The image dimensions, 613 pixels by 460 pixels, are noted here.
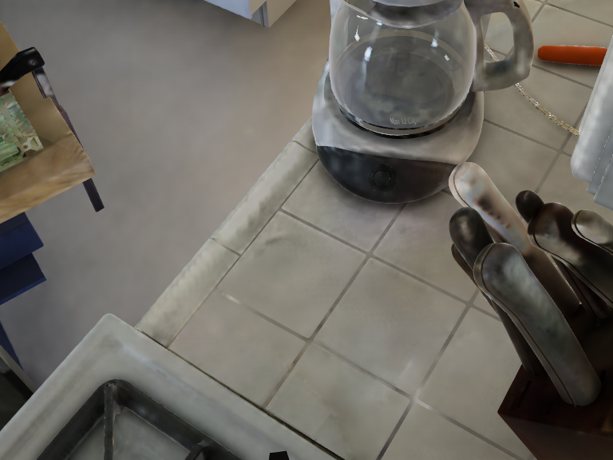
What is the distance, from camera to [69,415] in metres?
0.69

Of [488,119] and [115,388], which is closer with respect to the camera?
[115,388]

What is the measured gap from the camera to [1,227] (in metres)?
1.56

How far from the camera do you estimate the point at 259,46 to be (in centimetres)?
227.0

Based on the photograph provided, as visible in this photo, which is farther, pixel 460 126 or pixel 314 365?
pixel 460 126

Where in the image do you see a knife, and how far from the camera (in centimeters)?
[555, 351], 45.2 centimeters

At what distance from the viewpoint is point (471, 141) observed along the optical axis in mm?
806

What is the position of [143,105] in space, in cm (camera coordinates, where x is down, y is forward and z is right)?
(-35.3, 215.6, -46.4)

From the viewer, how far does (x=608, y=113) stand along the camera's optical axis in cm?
22.6

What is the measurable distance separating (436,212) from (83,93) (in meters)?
1.64

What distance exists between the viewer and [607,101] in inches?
8.77

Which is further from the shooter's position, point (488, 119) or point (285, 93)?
point (285, 93)

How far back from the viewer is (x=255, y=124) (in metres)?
2.10

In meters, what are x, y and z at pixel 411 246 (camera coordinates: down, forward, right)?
(0.017, 0.778, 0.108)

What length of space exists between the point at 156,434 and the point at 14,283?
39.95 inches

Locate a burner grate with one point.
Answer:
[124, 395]

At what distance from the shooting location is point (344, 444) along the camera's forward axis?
667mm

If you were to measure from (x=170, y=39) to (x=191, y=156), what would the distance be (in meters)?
0.47

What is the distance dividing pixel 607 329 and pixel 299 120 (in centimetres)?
164.3
